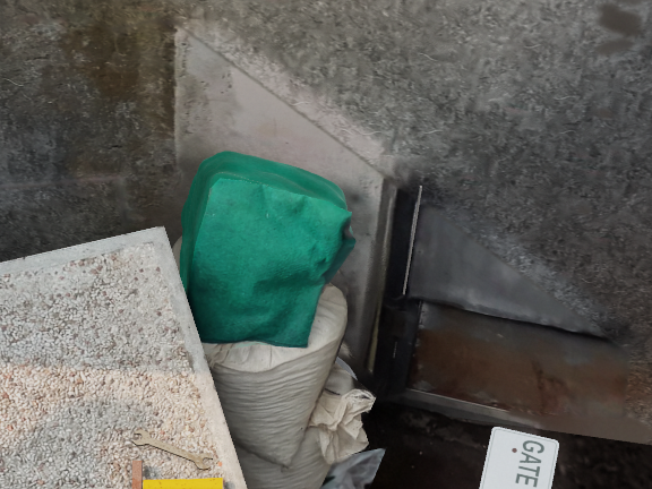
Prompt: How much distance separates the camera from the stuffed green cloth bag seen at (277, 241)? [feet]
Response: 9.2 feet.

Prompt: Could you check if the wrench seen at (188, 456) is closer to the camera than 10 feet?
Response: yes

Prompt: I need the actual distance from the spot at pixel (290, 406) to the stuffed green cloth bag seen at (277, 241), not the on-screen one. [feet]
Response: Just about 1.1 feet.

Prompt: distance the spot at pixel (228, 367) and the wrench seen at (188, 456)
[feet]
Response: It's about 1.4 feet.

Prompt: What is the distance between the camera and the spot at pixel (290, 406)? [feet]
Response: Its depth is about 9.7 feet.

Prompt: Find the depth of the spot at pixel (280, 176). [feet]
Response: That's 9.6 feet.

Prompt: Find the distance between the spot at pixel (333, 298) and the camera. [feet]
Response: The camera is 10.0 feet from the spot at pixel (333, 298).

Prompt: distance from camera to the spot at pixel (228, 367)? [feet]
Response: The spot at pixel (228, 367) sits about 9.5 feet away.

